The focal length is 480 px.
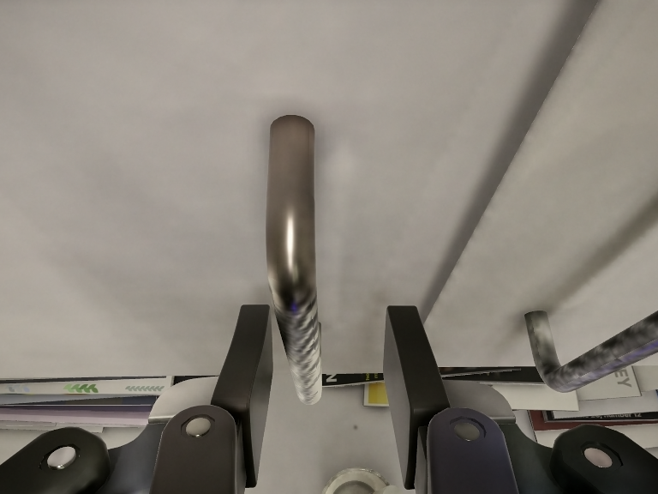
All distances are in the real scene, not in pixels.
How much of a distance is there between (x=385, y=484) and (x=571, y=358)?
0.41 m

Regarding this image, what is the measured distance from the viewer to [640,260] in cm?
13.7

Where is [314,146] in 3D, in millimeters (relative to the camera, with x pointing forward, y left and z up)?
(80, 3, 17)

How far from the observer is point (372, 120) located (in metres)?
0.08

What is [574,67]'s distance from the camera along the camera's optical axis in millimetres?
76

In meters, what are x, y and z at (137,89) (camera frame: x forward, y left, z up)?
(0.074, 0.030, 0.024)

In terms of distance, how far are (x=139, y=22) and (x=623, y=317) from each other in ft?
0.61

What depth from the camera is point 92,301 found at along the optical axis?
5.90 inches

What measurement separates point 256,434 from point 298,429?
2.048 feet

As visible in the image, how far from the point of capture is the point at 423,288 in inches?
5.71

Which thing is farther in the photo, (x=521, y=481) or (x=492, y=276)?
(x=492, y=276)

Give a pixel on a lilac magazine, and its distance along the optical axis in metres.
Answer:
(121, 415), 0.665 metres

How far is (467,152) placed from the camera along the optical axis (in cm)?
8.9

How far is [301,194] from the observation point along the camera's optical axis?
0.237 feet

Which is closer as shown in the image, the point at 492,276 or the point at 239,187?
the point at 239,187

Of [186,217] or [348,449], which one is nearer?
[186,217]

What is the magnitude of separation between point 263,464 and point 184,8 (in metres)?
0.68

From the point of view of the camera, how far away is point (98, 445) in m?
0.07
